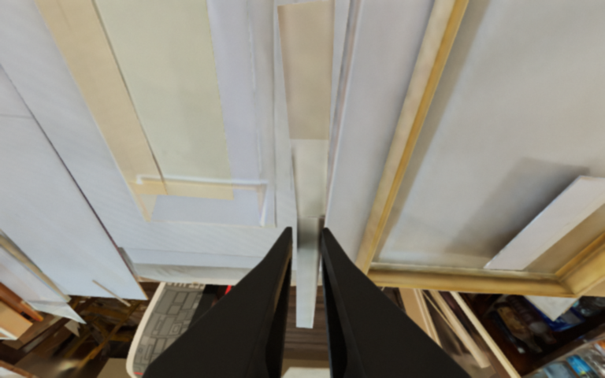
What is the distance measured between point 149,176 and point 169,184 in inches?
0.57

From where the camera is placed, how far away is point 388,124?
0.131m

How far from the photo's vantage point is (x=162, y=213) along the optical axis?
0.579ft

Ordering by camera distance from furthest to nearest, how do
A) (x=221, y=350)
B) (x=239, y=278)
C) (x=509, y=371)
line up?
(x=509, y=371), (x=239, y=278), (x=221, y=350)

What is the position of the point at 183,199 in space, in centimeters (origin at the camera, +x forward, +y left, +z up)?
(16.7, 9.6, -0.9)

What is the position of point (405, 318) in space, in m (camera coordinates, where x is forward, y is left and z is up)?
(0.049, -0.025, -0.031)

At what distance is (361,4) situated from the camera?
10.0cm

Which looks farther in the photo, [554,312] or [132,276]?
[554,312]

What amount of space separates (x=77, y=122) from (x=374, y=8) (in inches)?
7.49

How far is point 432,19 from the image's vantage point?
0.099 metres

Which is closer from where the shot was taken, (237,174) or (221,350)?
(221,350)

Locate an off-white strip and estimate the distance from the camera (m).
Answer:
(313, 57), 0.065 m

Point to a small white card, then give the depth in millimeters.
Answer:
(553, 220), 152 millimeters

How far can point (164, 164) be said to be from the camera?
0.148 meters

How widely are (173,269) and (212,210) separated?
122mm

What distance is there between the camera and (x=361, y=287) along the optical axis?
0.060 metres

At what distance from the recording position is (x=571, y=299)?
90.0cm

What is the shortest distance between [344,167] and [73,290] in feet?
1.228

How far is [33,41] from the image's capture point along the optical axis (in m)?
0.111
